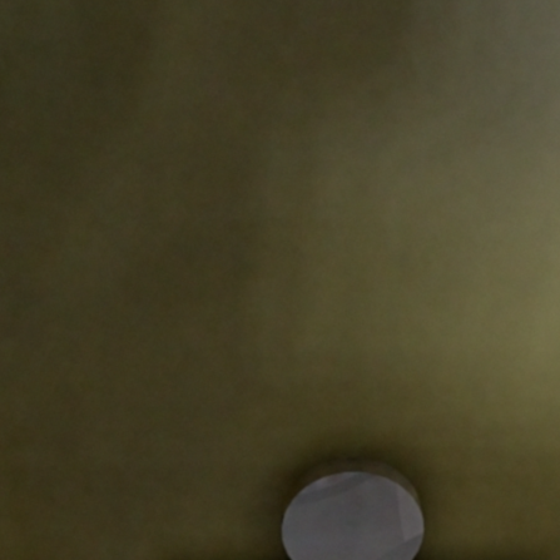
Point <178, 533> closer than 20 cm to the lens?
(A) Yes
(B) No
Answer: A
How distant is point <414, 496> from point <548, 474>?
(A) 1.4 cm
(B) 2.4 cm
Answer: A
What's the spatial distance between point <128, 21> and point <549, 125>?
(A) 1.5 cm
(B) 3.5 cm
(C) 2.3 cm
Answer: B
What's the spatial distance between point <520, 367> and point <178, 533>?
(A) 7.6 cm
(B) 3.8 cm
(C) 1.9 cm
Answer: B
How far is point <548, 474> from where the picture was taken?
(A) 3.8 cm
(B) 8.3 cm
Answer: B
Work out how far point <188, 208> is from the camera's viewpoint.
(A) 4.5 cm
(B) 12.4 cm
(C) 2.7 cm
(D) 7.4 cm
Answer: D
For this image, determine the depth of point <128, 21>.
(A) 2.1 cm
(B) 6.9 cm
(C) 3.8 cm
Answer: B
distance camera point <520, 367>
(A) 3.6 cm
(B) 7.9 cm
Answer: B
